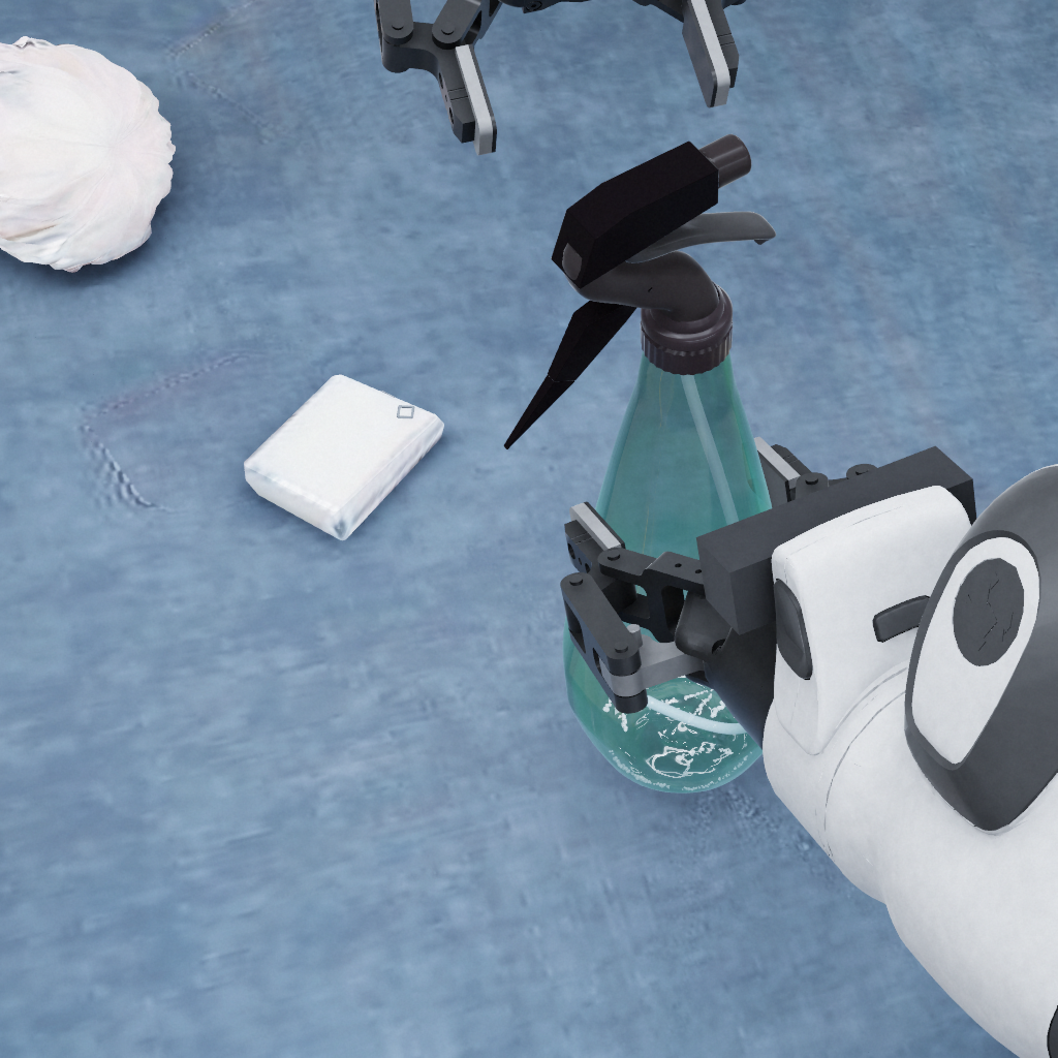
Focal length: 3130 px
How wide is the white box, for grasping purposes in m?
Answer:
Approx. 0.07 meters
